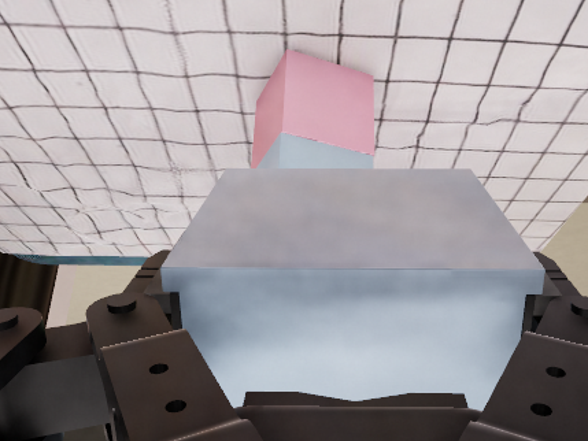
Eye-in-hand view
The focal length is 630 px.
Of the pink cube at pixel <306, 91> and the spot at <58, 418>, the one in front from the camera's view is the spot at <58, 418>.
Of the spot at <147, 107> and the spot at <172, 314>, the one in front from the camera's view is the spot at <172, 314>.
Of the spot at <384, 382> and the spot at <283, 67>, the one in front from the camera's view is the spot at <384, 382>.
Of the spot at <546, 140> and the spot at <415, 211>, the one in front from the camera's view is the spot at <415, 211>.
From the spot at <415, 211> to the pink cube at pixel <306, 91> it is 31.9 cm.
